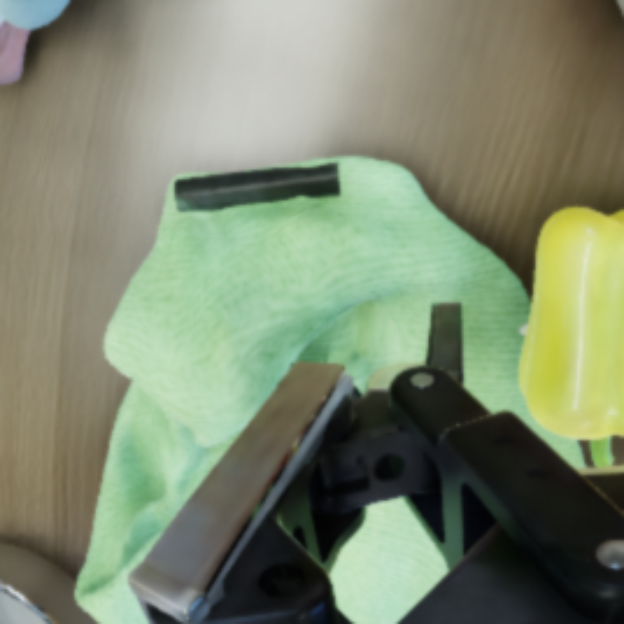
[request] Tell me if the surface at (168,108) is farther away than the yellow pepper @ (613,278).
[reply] Yep
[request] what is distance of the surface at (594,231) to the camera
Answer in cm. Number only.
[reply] 14.2
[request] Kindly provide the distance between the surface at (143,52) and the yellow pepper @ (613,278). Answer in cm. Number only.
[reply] 14.9
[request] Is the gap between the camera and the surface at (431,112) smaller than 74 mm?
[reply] Nope
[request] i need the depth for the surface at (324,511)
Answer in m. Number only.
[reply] 0.122
